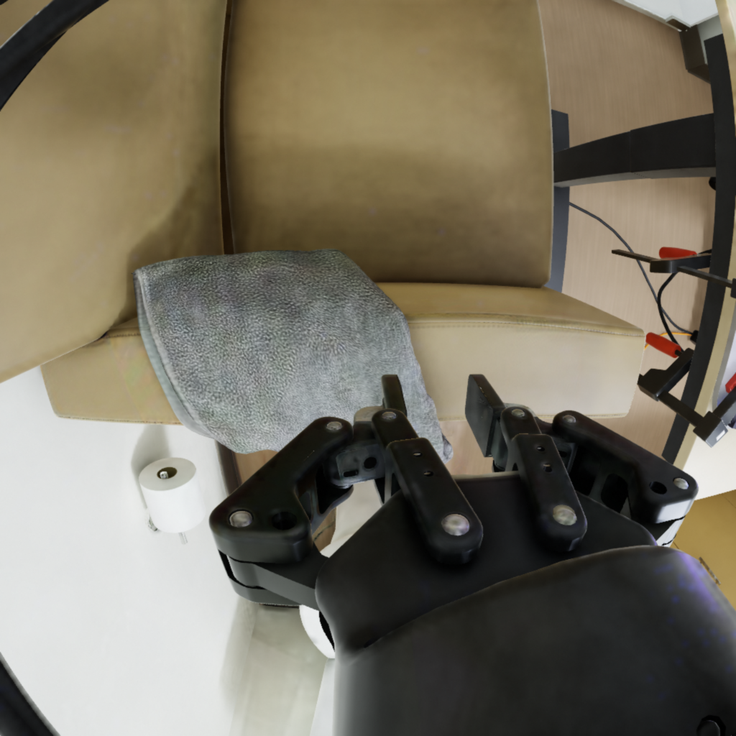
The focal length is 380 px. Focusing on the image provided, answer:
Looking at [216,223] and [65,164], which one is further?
[216,223]

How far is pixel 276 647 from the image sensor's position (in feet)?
3.80

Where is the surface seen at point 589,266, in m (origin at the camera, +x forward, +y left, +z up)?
(0.972, -0.653, 0.300)

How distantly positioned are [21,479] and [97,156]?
41.3 cm

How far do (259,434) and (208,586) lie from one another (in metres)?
0.89

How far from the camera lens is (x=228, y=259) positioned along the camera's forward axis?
1.112 feet

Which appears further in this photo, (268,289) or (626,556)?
(268,289)

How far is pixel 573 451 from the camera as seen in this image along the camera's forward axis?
120 mm

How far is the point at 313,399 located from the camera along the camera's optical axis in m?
0.32

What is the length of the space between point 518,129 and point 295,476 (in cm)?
55.7

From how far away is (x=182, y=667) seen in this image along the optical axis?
0.66 m

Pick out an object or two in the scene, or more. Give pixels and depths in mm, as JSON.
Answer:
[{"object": "white toilet paper roll", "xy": [185, 510], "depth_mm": 627}]

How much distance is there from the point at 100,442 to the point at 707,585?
0.72 m

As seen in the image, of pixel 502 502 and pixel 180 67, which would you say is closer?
pixel 502 502

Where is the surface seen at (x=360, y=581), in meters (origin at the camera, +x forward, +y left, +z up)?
(0.066, 0.001, -0.042)

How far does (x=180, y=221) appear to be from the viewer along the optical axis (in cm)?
40.1

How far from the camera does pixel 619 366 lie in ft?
1.10

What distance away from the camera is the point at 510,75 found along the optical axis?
41.0 cm
